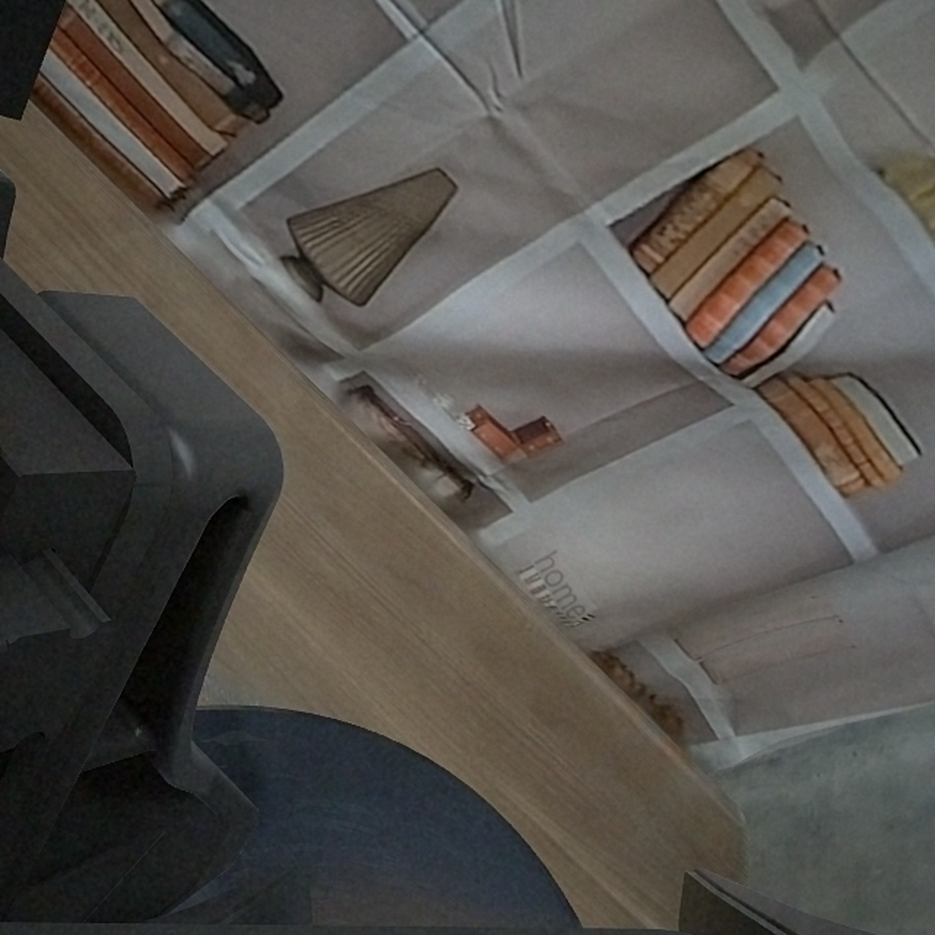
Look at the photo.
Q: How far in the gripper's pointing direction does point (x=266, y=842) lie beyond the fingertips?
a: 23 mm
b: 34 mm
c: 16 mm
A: b
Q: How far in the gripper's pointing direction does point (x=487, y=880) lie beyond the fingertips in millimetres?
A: 10 mm
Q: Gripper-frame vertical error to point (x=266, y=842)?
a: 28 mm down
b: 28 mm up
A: a
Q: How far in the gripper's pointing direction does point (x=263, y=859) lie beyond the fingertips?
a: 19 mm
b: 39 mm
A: b
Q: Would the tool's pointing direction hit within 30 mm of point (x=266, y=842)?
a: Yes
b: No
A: b
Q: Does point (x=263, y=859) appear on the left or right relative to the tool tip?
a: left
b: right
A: a
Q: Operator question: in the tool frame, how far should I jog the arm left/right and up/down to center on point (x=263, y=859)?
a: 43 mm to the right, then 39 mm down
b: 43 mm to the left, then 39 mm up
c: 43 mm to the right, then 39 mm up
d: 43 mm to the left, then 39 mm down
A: d
